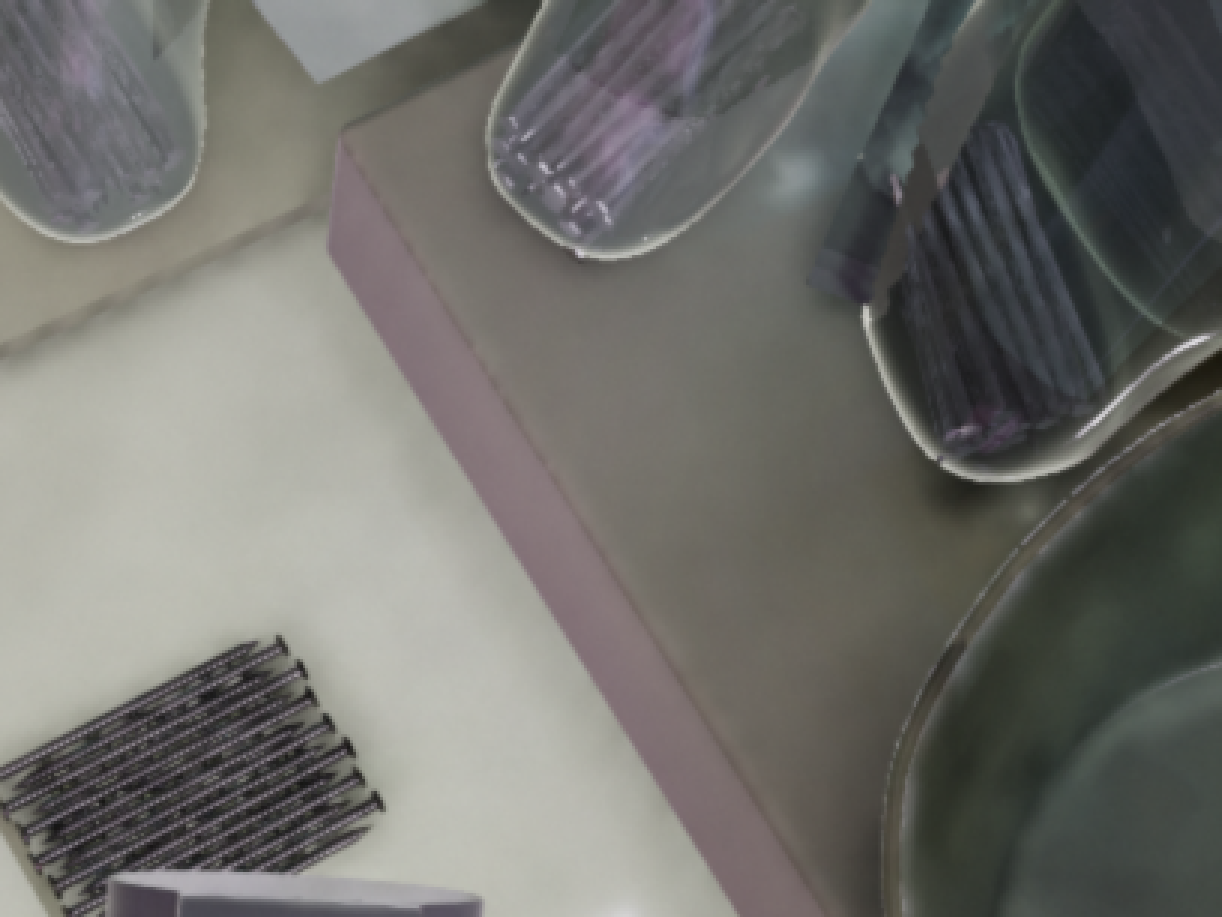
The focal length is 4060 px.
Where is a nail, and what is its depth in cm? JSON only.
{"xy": [130, 795], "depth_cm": 97.3}
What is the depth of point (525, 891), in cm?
98.0
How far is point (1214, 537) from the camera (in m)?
0.92
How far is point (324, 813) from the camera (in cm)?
97.8
